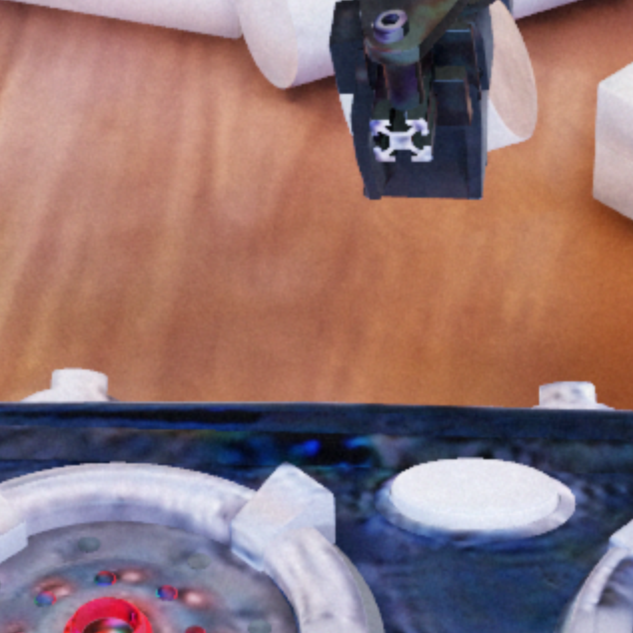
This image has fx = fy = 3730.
Operator: What's the depth of the spot at pixel 10,44 in this frame?
Robot: 83.0 centimeters
Operator: Depth of the spot at pixel 442,134 from the viewer?
Robot: 70.7 centimeters
Operator: From where this photo was taken, how far away is the spot at pixel 152,356?
Robot: 74.4 centimeters
